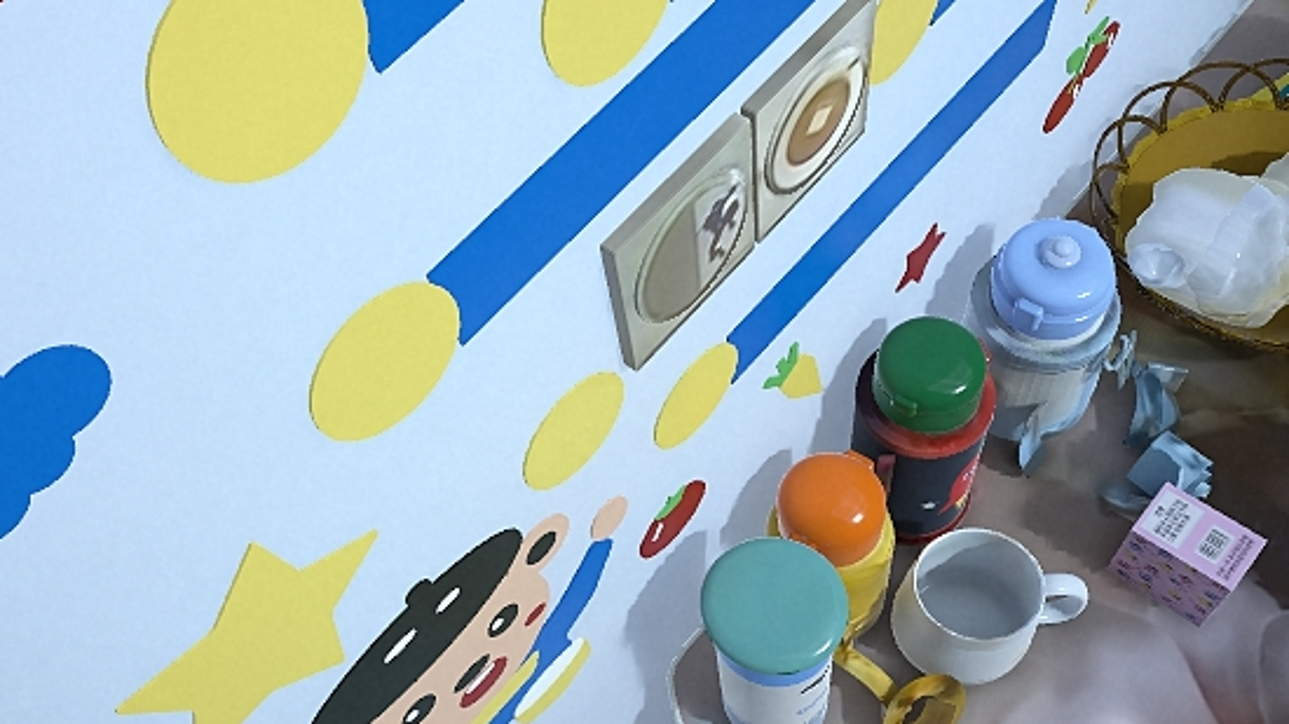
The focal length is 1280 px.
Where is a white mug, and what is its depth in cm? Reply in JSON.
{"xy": [940, 619], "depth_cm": 88.2}
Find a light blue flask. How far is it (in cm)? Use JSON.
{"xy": [1053, 394], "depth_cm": 87.3}
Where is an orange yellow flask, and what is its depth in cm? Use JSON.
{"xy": [873, 579], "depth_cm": 80.2}
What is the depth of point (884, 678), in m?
0.85
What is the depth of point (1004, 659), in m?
0.82
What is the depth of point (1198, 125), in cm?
99.0
